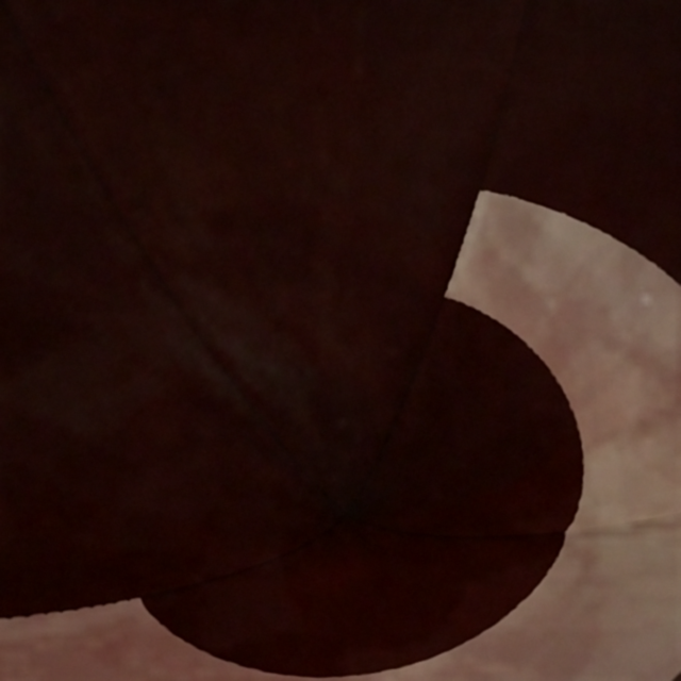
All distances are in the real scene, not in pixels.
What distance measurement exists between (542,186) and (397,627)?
88mm

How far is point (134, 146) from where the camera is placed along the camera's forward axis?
103mm

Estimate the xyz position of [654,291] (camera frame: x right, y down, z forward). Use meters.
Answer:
(0.052, -0.008, 0.076)

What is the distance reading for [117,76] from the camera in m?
0.10

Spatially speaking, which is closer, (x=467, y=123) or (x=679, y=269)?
(x=679, y=269)

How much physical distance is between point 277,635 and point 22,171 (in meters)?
0.09

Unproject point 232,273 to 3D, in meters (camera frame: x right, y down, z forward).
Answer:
(-0.027, -0.017, 0.116)

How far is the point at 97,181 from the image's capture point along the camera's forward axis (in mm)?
98

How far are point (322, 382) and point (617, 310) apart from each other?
0.07 m

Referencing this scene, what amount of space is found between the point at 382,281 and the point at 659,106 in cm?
6.5

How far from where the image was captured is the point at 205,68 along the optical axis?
0.348 feet

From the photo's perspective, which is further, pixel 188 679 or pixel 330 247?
pixel 330 247

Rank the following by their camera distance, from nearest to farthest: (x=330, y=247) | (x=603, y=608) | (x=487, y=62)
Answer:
(x=603, y=608) < (x=487, y=62) < (x=330, y=247)

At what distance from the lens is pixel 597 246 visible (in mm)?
88

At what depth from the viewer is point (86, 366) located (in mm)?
90

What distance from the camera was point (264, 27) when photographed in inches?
4.17

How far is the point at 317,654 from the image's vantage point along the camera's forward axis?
0.200 ft

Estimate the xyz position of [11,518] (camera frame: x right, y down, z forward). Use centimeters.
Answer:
(-4.4, 2.4, 6.2)

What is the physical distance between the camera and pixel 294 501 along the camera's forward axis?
110 millimetres

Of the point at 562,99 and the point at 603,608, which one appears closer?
the point at 603,608

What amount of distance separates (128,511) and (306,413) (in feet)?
0.17

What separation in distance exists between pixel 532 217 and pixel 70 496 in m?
0.10

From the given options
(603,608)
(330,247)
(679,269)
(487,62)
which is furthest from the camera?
(330,247)
